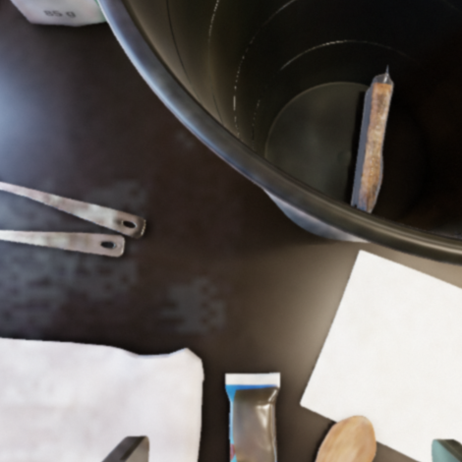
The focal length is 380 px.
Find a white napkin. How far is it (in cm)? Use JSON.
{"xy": [434, 379], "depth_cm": 35.7}
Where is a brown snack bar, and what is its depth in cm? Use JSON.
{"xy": [371, 139], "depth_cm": 34.8}
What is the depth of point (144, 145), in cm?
38.8
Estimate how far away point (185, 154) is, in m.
0.39
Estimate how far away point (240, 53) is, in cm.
27.6
